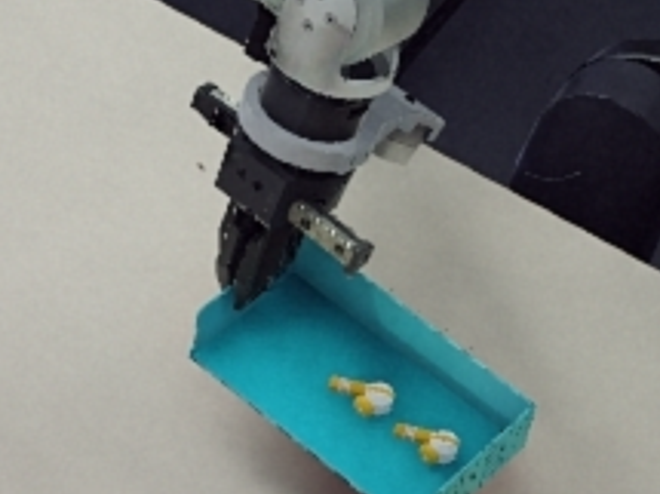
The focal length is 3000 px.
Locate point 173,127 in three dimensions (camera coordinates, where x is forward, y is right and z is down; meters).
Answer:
(1.598, -0.083, -0.064)

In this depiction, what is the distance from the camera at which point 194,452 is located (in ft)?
4.79

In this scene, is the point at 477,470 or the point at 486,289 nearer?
the point at 477,470

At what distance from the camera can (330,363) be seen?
1.42m

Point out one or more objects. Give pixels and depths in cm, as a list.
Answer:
- turquoise tray [311, 323]: 143.3 cm

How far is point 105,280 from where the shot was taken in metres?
1.52

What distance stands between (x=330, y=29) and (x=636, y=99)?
0.49m

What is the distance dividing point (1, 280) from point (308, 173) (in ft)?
0.78

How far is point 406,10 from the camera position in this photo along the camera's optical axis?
4.281 ft

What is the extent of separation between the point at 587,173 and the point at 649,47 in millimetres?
89

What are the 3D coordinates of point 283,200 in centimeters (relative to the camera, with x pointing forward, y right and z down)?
(134.3, -2.1, -2.1)

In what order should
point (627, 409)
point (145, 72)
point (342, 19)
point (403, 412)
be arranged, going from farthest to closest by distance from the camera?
point (145, 72), point (627, 409), point (403, 412), point (342, 19)

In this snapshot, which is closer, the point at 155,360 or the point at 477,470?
the point at 477,470

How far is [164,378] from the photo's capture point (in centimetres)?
148.8

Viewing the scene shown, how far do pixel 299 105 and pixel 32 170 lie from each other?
28.3 centimetres

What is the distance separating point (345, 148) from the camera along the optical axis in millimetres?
1336

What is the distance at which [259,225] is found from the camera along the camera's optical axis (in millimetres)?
1392

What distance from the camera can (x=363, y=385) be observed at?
1.41 meters
